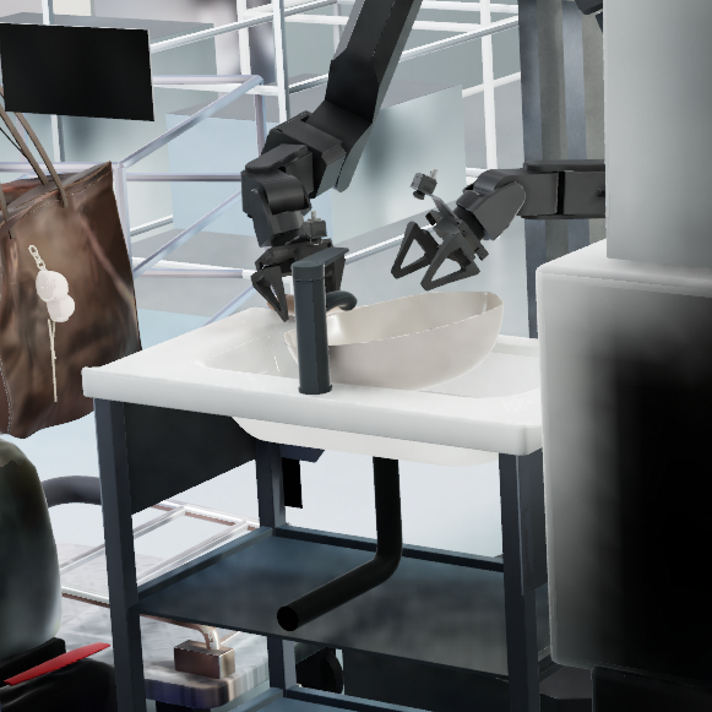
Operator: how far between the spot at (x=617, y=511) and the brown leather bag at (x=61, y=302)
Robot: Around 1.0 m
Operator: If I'm looking through this camera, how far away is the black tap at (x=299, y=268)?
Robot: Around 4.3 m
Operator: how far away is the brown leather bag at (x=61, y=302) from the camera in this shot
Robot: Around 4.5 m
Operator: Camera distance of the spot at (x=532, y=352)?
Robot: Around 4.5 m
Operator: What distance is the spot at (x=667, y=645) from the camera at?
Robot: Around 4.0 m
Operator: camera to the spot at (x=617, y=511) distance pls
Robot: Around 4.0 m
